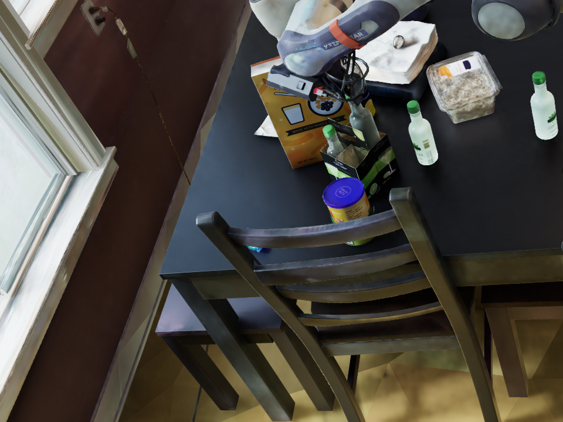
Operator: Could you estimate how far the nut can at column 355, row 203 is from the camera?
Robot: 1.62m.
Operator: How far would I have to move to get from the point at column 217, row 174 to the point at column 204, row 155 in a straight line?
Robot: 0.10m.
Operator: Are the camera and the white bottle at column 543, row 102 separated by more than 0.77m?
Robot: Yes.
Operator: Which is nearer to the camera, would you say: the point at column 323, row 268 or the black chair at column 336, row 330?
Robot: The point at column 323, row 268.
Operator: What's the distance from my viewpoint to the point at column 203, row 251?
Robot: 1.86m.
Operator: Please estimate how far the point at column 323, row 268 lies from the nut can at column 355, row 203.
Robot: 0.15m.
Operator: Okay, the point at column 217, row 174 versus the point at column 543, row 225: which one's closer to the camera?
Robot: The point at column 543, row 225.
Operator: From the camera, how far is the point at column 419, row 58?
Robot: 1.95m.
